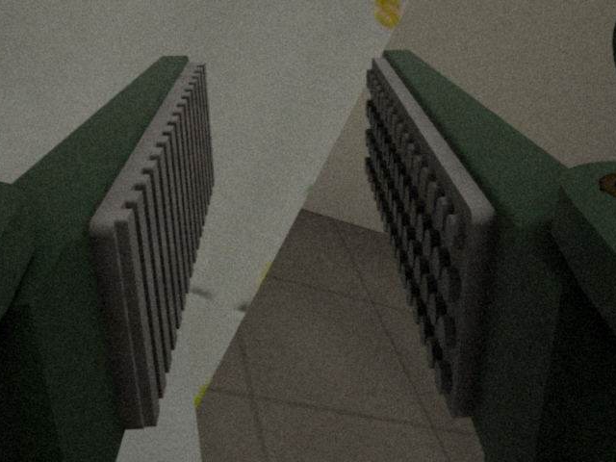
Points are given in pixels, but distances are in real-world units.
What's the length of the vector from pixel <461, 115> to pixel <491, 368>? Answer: A string stretched from pixel <461, 115> to pixel <491, 368> would measure 1.3 inches.
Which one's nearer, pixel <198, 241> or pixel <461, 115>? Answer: Weighing pixel <198, 241> against pixel <461, 115> for camera distance, the nearer is pixel <461, 115>.
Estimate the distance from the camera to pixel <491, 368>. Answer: Seen from the camera, pixel <491, 368> lies at a depth of 2.3 inches.
